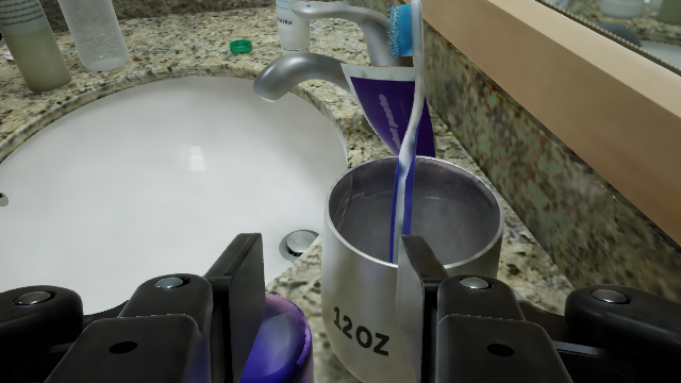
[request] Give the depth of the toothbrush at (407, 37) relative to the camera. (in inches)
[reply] 8.3 inches
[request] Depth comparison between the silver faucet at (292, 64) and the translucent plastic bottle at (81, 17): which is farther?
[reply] the translucent plastic bottle
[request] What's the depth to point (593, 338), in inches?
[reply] 2.5 inches
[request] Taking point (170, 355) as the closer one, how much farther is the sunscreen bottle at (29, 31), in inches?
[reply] 18.6 inches
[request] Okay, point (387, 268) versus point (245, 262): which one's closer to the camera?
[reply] point (245, 262)
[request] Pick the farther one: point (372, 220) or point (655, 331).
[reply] point (372, 220)
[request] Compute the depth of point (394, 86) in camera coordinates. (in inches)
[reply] 10.8 inches
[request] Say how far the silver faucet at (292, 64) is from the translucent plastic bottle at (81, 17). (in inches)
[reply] 12.6 inches
